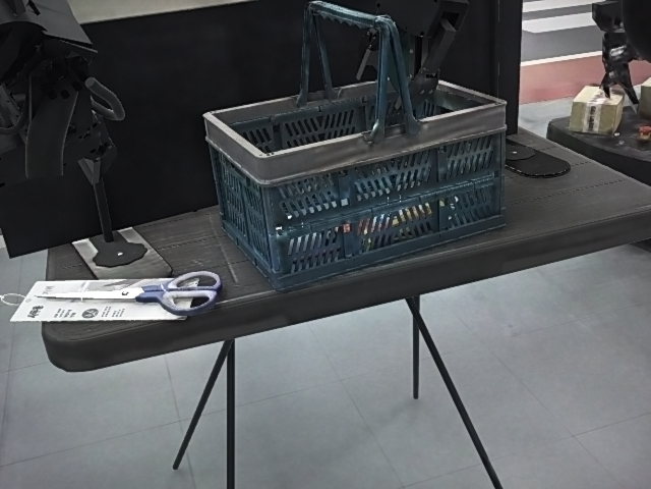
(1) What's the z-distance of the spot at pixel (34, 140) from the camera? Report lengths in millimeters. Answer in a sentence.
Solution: I'd estimate 436 millimetres.
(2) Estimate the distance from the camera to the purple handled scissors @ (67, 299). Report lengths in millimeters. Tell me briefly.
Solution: Around 774 millimetres.
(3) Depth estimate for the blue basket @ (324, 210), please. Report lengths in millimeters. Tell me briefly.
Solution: 754 millimetres or so.
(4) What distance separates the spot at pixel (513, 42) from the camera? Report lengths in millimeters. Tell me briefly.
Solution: 1095 millimetres or so.
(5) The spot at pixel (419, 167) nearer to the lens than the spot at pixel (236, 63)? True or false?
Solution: true
